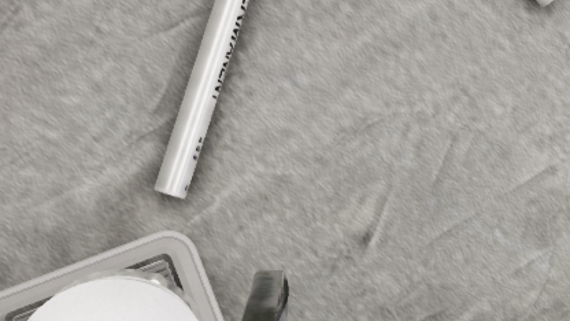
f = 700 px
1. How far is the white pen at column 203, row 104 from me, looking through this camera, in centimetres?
31.2 cm
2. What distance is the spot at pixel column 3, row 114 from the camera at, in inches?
12.4 in
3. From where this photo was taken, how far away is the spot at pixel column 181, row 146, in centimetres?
31.0 cm
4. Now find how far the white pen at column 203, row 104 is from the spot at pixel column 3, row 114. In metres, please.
0.087 m
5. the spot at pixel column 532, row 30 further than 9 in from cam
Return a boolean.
true
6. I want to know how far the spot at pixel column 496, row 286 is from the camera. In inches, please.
13.5 in
